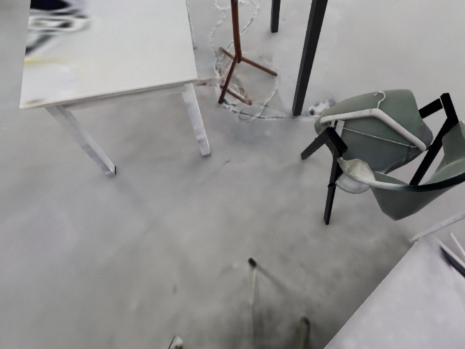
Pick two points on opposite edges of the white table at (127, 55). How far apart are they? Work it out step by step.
Real size ≈ 61.9 cm
Endpoints: (23, 69), (195, 46)
Size in the image = √((195 - 23)² + (69 - 46)²) = 174 px
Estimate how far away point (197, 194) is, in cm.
185.8
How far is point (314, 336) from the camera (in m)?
1.580
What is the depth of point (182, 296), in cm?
164.6
